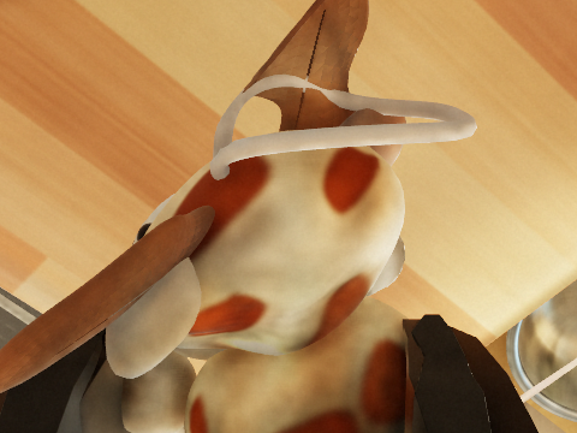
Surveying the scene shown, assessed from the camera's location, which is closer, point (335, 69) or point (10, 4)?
point (335, 69)

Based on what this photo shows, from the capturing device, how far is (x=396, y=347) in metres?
0.13

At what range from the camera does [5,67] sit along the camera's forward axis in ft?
0.73

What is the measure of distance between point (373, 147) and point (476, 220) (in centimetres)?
12.3

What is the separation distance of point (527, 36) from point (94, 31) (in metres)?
0.09

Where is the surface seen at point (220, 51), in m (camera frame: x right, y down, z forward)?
(-0.015, -0.036, 0.219)

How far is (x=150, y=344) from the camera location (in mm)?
101

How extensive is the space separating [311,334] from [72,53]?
12.4 centimetres

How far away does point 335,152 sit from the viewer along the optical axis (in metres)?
0.12

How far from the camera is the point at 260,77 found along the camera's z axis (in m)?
0.11

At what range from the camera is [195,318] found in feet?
0.34

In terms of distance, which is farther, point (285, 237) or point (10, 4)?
point (10, 4)

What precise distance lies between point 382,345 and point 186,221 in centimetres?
4.0

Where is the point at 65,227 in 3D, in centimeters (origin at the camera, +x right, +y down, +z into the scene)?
(-5.5, 0.3, 24.5)

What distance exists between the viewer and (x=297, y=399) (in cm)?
11.8

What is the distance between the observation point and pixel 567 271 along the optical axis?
25.0 cm

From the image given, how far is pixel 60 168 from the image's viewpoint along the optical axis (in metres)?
0.24

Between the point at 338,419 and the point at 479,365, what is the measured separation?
1.8 cm

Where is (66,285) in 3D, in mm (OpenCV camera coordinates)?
(-57, 18, 255)
